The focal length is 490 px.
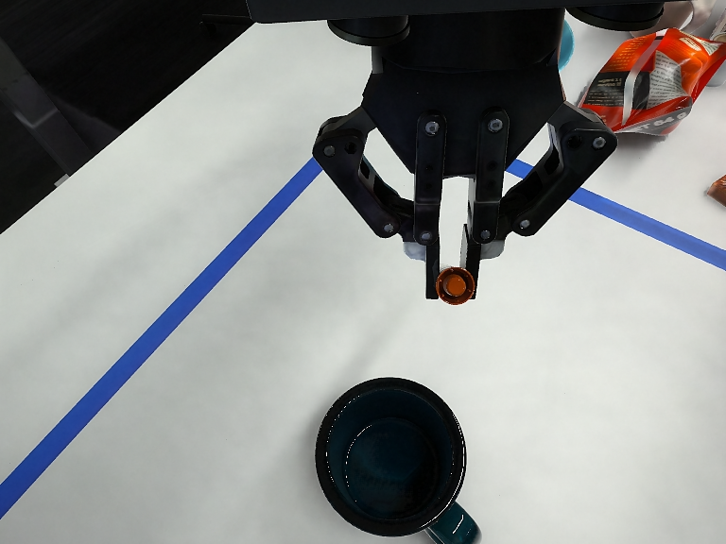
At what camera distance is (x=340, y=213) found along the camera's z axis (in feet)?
1.792

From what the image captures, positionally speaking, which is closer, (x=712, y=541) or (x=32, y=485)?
(x=712, y=541)

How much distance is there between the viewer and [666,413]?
421mm

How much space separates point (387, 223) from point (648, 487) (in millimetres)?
335

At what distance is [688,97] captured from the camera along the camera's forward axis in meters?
0.490

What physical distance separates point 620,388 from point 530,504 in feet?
0.434

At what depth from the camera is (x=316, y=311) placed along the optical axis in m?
0.489

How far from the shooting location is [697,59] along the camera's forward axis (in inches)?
20.30

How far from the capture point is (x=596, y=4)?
10.3cm

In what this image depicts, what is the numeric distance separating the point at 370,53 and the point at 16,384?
1.889 feet

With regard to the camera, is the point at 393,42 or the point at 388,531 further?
the point at 388,531

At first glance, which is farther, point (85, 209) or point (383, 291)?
point (85, 209)

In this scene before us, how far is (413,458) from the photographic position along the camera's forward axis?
40.3 centimetres

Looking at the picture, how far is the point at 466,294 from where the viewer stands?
0.803ft

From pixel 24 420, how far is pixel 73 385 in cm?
5.0

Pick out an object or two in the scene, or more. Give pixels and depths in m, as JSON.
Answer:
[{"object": "dark teal mug", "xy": [387, 474], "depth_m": 0.398}, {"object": "red snack bag", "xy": [662, 60], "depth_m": 0.522}]

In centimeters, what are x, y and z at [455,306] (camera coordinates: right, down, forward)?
(9.1, 3.4, 48.3)

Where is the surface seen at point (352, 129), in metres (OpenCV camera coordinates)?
(-0.005, -0.063, 0.216)
